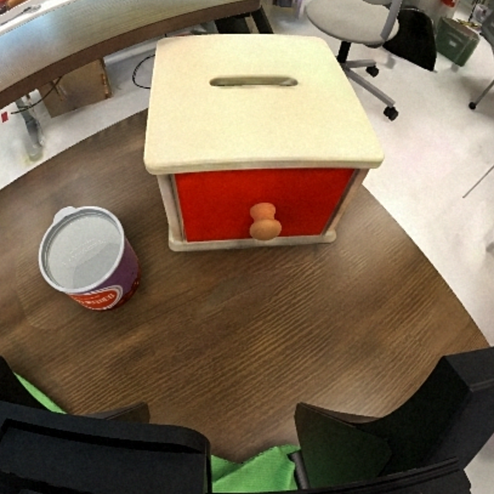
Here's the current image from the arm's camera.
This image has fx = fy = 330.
Quick one: lateral offset from the jaws to the purple container @ (109, 301)? A rough figure will do. Answer: Roughly 8cm to the left for the purple container @ (109, 301).
Camera-to-purple container @ (109, 301) range? A rough figure will do. Answer: It's 23cm away.
gripper to the wooden box @ (310, 151) move?? left right up down fwd back
A rough figure will do. Answer: About 5cm to the right, 12cm up and 8cm forward.
Left or right: which way must the jaws travel to line up with the spot at pixel (89, 176)? Answer: Easy: left.
State the up/down offset of the spot at pixel (89, 176) from the gripper's pointing line in the end effector's frame. A rough figure will do. Answer: Estimate: 8cm up.
